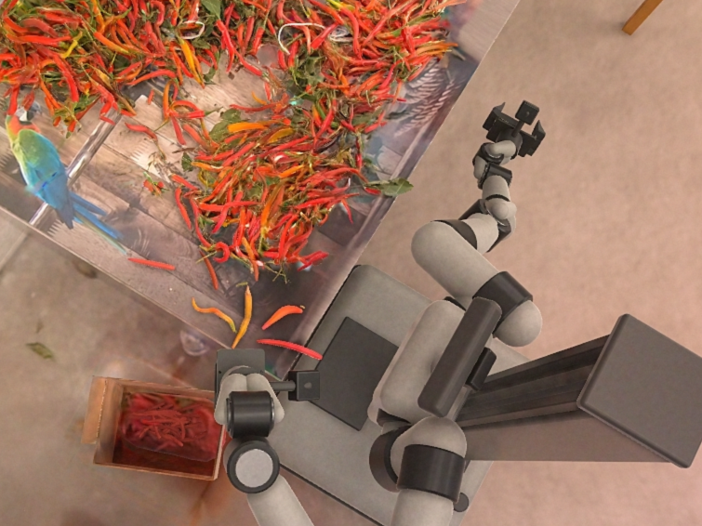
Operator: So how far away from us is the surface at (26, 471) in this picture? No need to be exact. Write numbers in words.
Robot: One hundred ninety-five centimetres
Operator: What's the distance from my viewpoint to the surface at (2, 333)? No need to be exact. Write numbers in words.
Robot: Two hundred one centimetres
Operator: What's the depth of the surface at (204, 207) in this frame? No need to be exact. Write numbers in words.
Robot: One hundred thirty-eight centimetres
